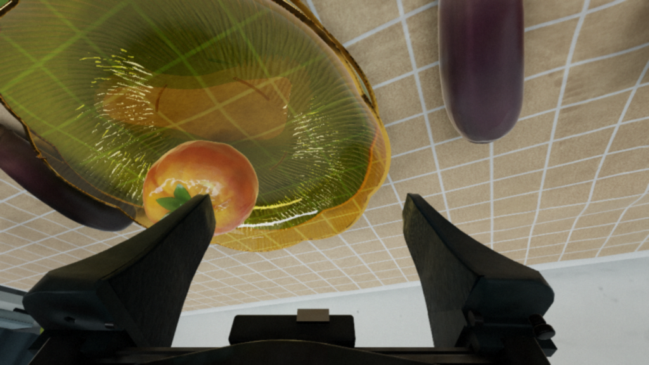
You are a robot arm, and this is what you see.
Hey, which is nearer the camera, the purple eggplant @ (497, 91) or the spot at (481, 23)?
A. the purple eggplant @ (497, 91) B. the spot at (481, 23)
B
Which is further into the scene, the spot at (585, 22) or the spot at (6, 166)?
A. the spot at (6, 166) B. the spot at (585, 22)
A
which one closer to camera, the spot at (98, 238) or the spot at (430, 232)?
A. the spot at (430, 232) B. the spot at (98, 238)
A
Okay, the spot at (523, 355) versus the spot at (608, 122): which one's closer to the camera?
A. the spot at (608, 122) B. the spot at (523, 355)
B
